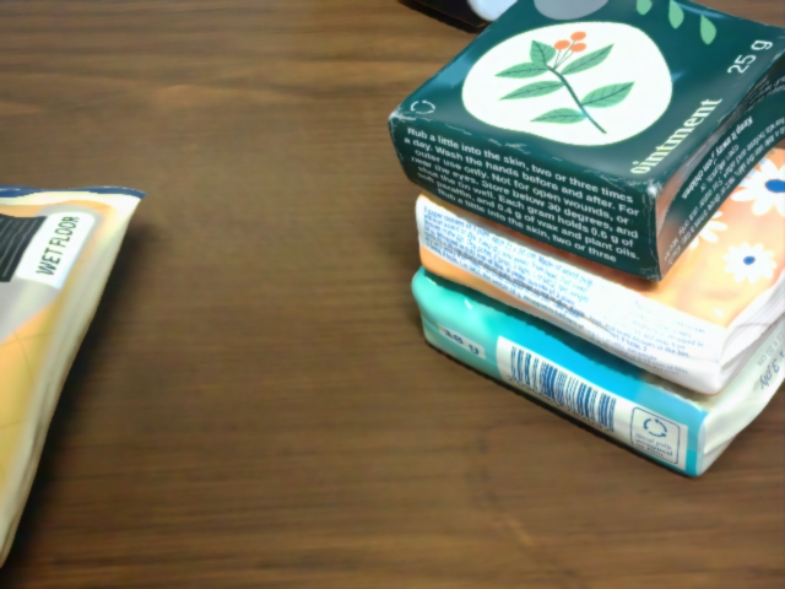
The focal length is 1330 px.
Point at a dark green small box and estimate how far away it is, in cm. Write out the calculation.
Location: (665, 127)
Endpoints: (446, 63), (754, 166)
Size in pixels = sqrt((754 - 446)^2 + (166 - 63)^2) = 325 px
Actual size ≈ 6.4 cm
Depth = focal length * actual size / size in pixels = 1330 * 6.4 / 325 = 26.2 cm
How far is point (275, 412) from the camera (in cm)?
29.4
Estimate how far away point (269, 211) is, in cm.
34.8
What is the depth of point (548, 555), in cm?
26.2
